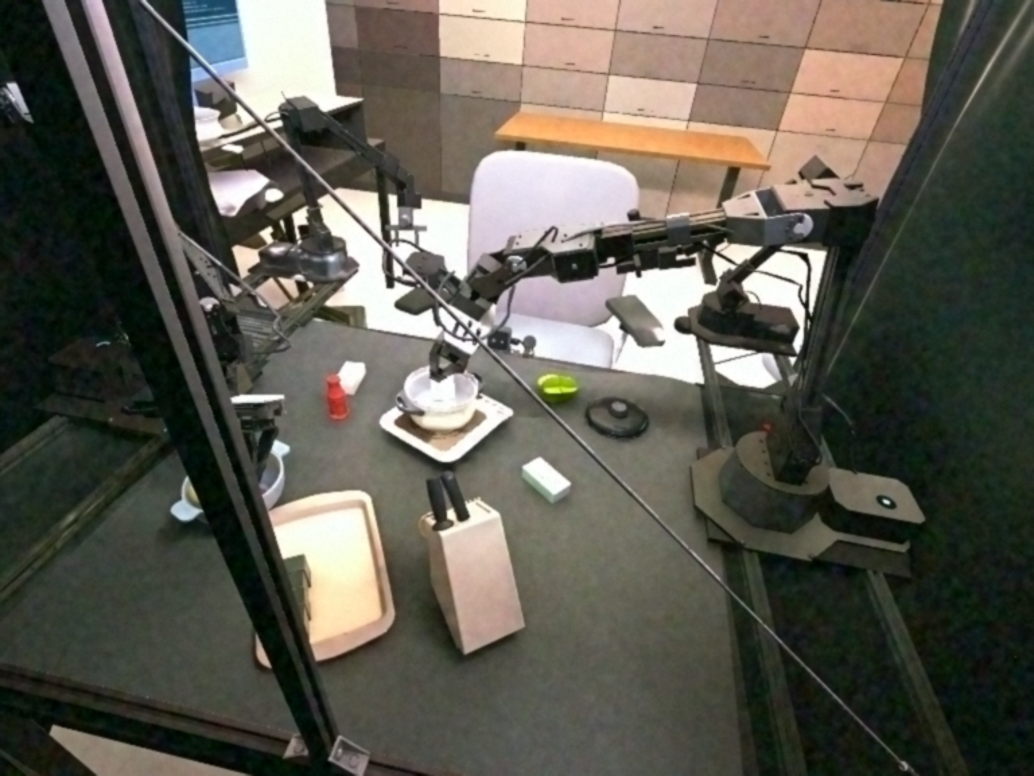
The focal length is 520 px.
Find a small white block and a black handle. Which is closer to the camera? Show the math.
Small white block: at (545, 478), depth ≈ 77.1 cm
Black handle: at (434, 500), depth ≈ 54.5 cm
Depths: 54.5 < 77.1
Closer to the camera: black handle
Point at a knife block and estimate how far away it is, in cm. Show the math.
Location: (481, 542)
Edge pixels: (460, 522), (487, 645)
Span in the image = √((487 − 460)² + (645 − 522)²) = 126 px
Physical span ≈ 14.0 cm
Distance from the camera = focal length × physical span ÷ span in the image = 520 × 14.0 ÷ 126 = 57.8 cm
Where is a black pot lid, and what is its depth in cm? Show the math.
Location: (609, 415)
Edge pixels: (584, 417), (648, 417)
Span in the image = 648 − 584 = 64 px
Physical span ≈ 11.3 cm
Distance from the camera = focal length × physical span ÷ span in the image = 520 × 11.3 ÷ 64 = 91.8 cm
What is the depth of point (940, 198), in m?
0.690
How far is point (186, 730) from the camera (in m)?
0.485
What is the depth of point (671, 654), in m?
0.594
